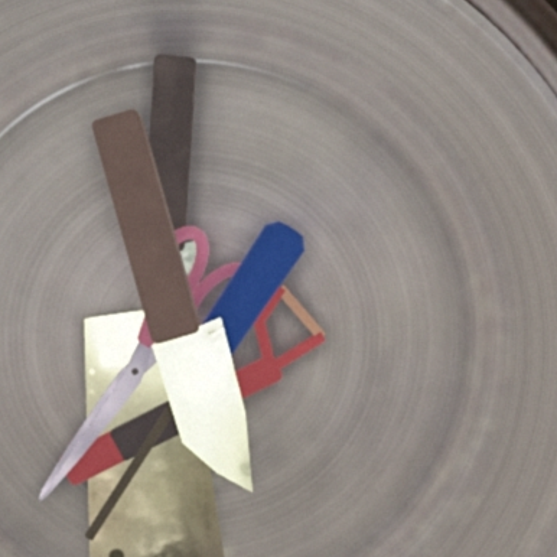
How far back from the lens is the blue handled screwdriver at pixel (267, 248)? -> From the lens, the blue handled screwdriver at pixel (267, 248) is about 476 mm away.
Between the surface at (549, 237) and the vegetable peeler at pixel (273, 367), what's closest to the camera? -> Of the surface at (549, 237) and the vegetable peeler at pixel (273, 367), the one in front from the camera's view is the surface at (549, 237).
Say the depth of the kitchen knife at pixel (132, 162). -> The kitchen knife at pixel (132, 162) lies at roughly 469 mm from the camera.
From the camera, how far is the pink scissors at pixel (120, 388)? -> The depth of the pink scissors at pixel (120, 388) is 488 mm.
Estimate the camera's range to the surface at (64, 230). -> The photo places the surface at (64, 230) at a depth of 502 mm.
Please verify whether the lens is less than 700 mm from the surface at (279, 12). Write 1 for yes and 0 for no. -> 1
Checking: how far is the surface at (388, 114) from my camera right now? -> Along the camera's viewing axis, the surface at (388, 114) is 492 mm out.
Give an estimate of the distance between the kitchen knife at pixel (132, 162) and the surface at (45, 137). -> Taking depth into account, the kitchen knife at pixel (132, 162) and the surface at (45, 137) are 67 mm apart.
